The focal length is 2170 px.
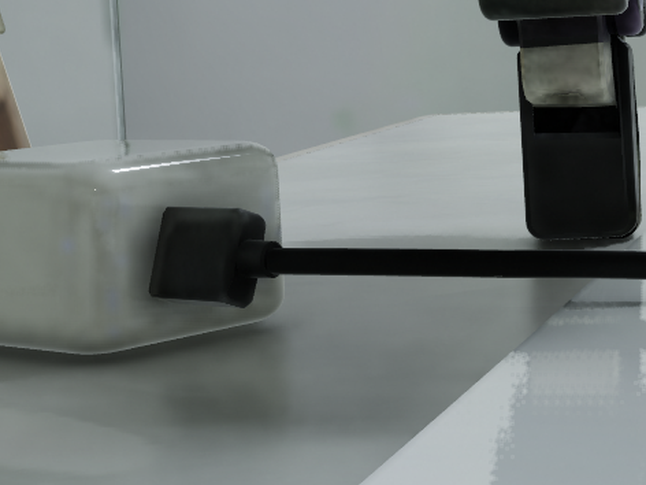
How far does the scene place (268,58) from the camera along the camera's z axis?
2.180 m

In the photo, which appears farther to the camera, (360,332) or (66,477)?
(360,332)

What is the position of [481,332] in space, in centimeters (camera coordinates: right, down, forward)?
(2.3, 1.3, 32.2)

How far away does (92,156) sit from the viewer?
322 mm

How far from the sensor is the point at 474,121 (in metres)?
0.822

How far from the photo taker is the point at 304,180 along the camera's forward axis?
0.602 m

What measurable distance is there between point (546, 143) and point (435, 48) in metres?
1.717

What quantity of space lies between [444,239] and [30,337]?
0.143m

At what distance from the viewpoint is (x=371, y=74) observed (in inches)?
84.77

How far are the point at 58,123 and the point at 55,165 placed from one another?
6.385 ft

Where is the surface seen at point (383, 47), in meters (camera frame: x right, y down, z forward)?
(0.060, -0.193, 2.146)

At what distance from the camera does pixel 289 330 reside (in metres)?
0.333

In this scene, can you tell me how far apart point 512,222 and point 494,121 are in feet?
1.152

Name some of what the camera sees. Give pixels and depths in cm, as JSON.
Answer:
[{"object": "phone charger", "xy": [18, 254], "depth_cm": 31.8}]

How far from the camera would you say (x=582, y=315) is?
10.94 inches

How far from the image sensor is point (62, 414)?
0.274 meters

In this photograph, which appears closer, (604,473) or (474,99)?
(604,473)

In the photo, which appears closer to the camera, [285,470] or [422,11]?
[285,470]
